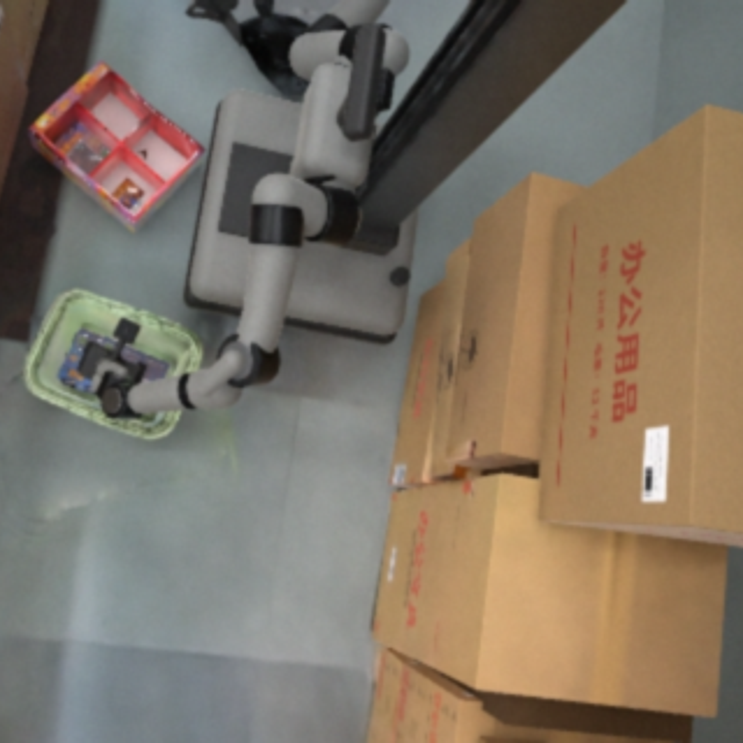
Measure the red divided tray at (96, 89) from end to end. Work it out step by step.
Actual size ≈ 30.8 cm
Endpoints: (60, 98), (171, 192)
Size in the image = √((171 - 60)² + (192 - 98)²) = 145 px
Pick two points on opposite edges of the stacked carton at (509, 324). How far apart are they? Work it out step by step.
Actual size ≈ 52.6 cm
Endpoints: (485, 468), (535, 171)
Size in the image = √((535 - 485)² + (468 - 171)²) = 301 px
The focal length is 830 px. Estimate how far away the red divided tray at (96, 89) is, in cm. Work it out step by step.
Distance from the camera = focal length × actual size / size in the image = 830 × 30.8 / 145 = 176.3 cm
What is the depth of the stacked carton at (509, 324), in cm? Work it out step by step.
Distance from the camera = focal length × actual size / size in the image = 830 × 52.6 / 301 = 145.0 cm
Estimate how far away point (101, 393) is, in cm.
152.9
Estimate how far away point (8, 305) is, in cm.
181.6
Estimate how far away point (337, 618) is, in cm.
188.8
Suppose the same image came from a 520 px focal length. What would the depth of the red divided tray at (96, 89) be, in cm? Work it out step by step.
Distance from the camera = focal length × actual size / size in the image = 520 × 30.8 / 145 = 110.5 cm
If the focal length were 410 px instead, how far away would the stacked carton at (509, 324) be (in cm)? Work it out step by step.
Distance from the camera = focal length × actual size / size in the image = 410 × 52.6 / 301 = 71.6 cm
